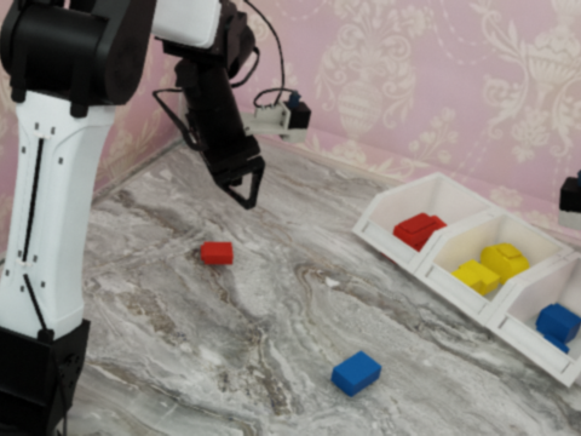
Input: I'd like the distance from the camera to the blue toy brick @ 562,328. In centimetres, please.
Output: about 87.4 cm
Input: If you stretched a string from pixel 130,213 straight to the blue toy brick @ 562,328, how long would it be (centimetres)?
Output: about 61.4 cm
Input: Which is closest to the camera between the small red toy brick @ 220,253 and pixel 132,116?
Output: the small red toy brick @ 220,253
